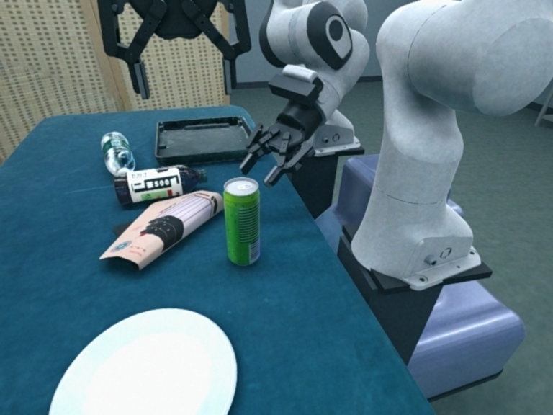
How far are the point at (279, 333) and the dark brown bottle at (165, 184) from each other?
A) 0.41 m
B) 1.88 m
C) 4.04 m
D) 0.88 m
A
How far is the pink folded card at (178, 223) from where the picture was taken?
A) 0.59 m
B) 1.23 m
A
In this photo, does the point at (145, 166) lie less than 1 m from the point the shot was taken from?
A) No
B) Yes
B
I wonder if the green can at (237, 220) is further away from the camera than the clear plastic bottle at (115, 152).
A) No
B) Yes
A
